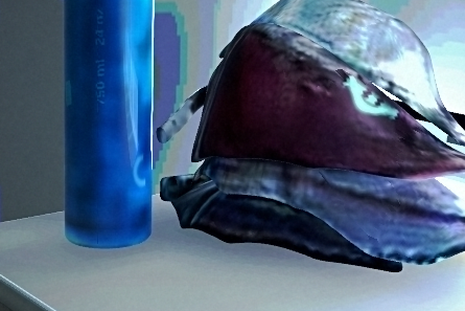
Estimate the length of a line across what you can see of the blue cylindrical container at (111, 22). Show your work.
Real size ≈ 6.9 cm
Edges: (64, 108), (152, 108)
Size in the image = 152 − 64 = 88 px
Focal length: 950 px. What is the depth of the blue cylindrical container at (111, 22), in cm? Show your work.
Depth = focal length × real size ÷ size in the image = 950 × 6.9 ÷ 88 = 74.5 cm
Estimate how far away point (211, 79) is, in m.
0.88
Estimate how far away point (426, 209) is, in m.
0.73
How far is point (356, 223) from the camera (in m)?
0.72
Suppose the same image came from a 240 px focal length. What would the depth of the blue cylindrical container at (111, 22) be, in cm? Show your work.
Depth = focal length × real size ÷ size in the image = 240 × 6.9 ÷ 88 = 18.8 cm
